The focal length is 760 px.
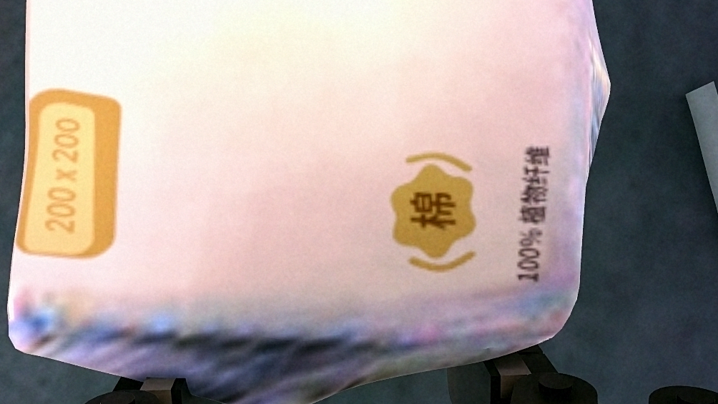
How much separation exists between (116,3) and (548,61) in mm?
72

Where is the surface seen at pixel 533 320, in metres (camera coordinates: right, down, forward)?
(0.028, 0.019, 0.121)

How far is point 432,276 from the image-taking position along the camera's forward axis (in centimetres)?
12.1

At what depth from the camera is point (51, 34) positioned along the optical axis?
0.123 metres

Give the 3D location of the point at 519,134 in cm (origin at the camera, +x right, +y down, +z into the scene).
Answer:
(2.6, -1.1, 12.4)

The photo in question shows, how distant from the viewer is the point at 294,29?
12.5 centimetres

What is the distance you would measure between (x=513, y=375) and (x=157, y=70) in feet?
0.248

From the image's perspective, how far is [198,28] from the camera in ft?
0.408

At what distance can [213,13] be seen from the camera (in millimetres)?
125

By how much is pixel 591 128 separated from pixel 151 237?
7.7 centimetres

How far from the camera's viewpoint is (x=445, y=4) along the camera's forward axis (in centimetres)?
12.7

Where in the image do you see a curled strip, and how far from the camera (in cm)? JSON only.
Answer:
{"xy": [704, 125], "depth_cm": 25.0}

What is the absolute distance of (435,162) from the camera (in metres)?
0.123

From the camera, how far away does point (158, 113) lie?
12.3cm

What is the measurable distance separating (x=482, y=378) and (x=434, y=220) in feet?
0.093
